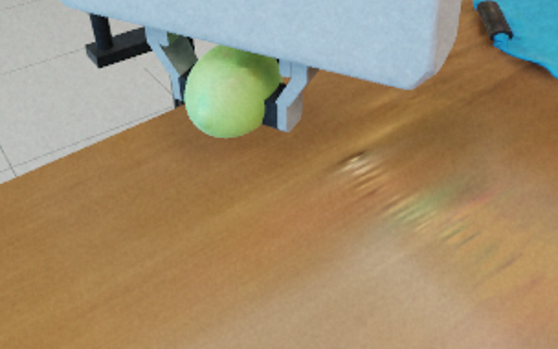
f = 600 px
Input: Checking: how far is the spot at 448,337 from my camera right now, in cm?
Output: 25 centimeters
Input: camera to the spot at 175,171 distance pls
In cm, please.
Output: 33 centimeters
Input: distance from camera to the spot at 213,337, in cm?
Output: 25 centimeters
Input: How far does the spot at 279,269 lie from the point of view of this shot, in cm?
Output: 28 centimeters
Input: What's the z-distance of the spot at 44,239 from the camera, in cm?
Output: 29 centimeters
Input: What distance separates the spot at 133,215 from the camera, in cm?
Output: 31 centimeters
